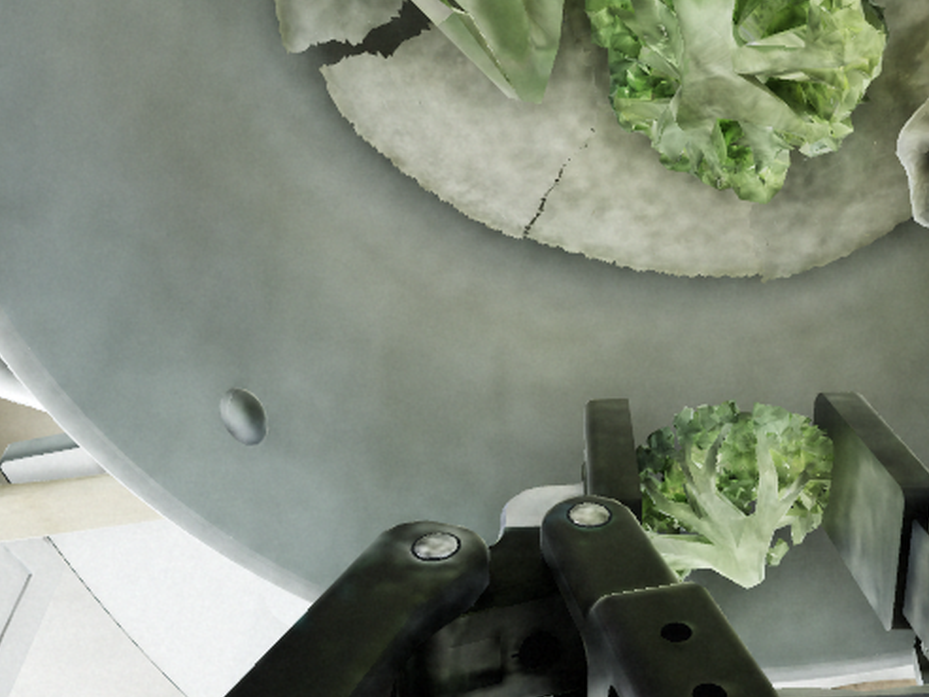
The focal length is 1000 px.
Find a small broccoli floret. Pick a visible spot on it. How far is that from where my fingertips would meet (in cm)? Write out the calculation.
Where the fingertips would meet: pixel (719, 443), depth ~ 17.2 cm
Small broccoli floret: pixel (722, 490), depth ~ 16.8 cm
Ahead = object depth - fingertip depth = 16.8 - 17.2 = -0.4 cm
Right of the fingertips ~ 0.0 cm
Down from the fingertips ~ 0.7 cm
Distance = sqrt(ahead**2 + right**2 + down**2) = sqrt((-0.4)**2 + 0.0**2 + 0.7**2) = 0.8 cm
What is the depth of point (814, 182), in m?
0.224
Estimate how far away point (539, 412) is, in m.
0.214
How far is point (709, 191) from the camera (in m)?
0.225
